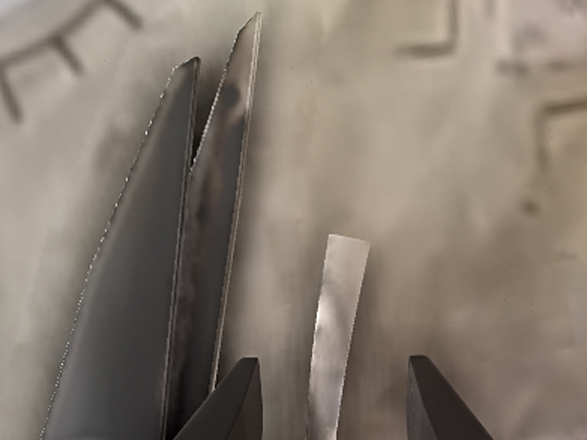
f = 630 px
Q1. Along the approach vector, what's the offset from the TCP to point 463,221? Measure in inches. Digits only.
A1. 0.9

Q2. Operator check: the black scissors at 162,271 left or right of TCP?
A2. left

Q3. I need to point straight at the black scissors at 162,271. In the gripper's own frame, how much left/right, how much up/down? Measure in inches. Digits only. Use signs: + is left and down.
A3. [1.2, -0.5]

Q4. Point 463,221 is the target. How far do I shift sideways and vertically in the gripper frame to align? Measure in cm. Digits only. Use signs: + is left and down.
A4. [-2.5, -1.7]

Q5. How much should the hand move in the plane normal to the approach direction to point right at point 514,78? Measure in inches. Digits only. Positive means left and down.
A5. [-1.4, -1.7]

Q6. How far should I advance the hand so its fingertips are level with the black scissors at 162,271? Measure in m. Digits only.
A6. 0.014

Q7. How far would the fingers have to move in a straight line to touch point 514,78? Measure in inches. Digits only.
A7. 2.6

